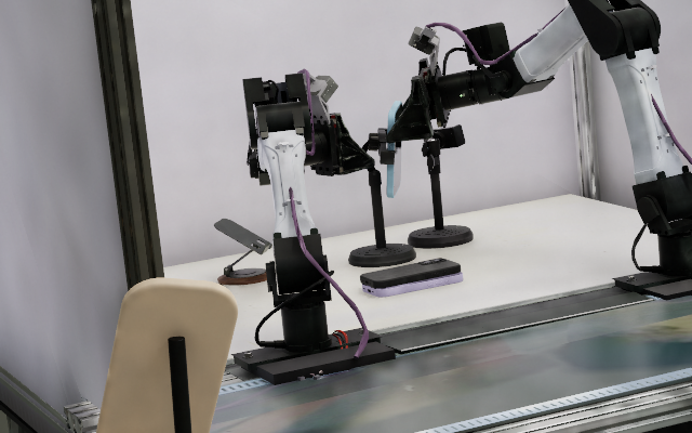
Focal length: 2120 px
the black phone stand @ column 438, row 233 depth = 11.9 ft
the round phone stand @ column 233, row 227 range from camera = 11.5 ft
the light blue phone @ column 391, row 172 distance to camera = 11.4 ft
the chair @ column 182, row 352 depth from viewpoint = 7.2 ft
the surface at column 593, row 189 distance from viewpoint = 13.0 ft
